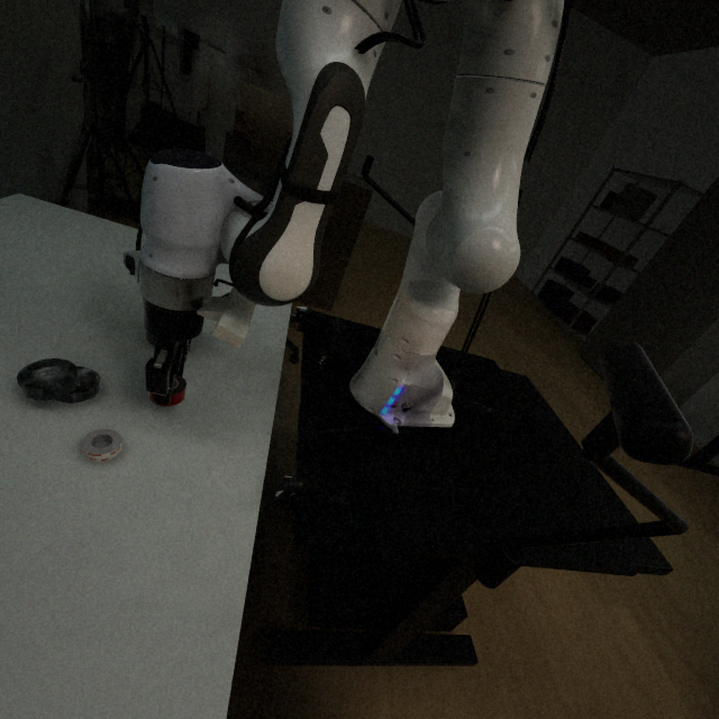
[request] I want to know how far the white tape roll at pixel (90, 455) is from pixel (78, 703).
[reply] 26.8 cm
[request] I want to know how far pixel (105, 622) is from pixel (507, 172).
[reply] 68.4 cm
[request] I want to know how far pixel (244, 245) is from pixel (219, 667).
[reply] 44.2 cm
[request] I want to know how far pixel (258, 379) is from pixel (212, 572).
[reply] 38.1 cm
[request] how far away is the white tape roll at pixel (90, 455) from the camera in this shot
[reply] 49.3 cm
[request] From where this photo was taken, how far away is pixel (105, 622)?
[reply] 37.4 cm
